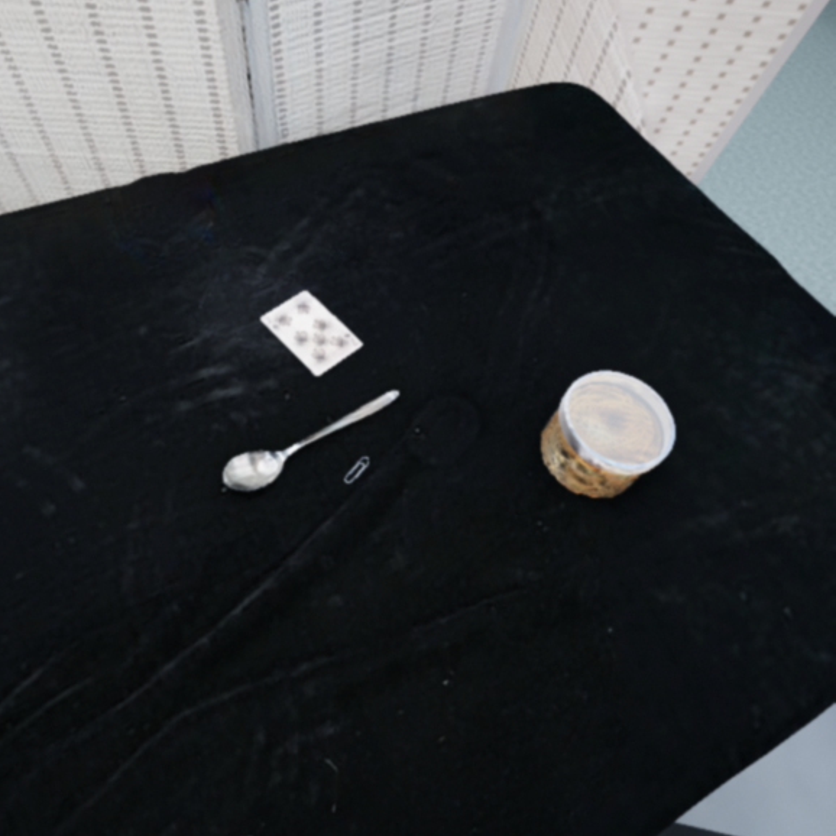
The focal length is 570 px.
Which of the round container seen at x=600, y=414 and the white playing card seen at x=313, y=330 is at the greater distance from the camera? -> white playing card
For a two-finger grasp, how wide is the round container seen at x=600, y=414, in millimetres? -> 84
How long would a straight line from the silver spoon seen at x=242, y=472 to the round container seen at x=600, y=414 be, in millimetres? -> 282
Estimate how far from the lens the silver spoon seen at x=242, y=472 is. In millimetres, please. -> 453
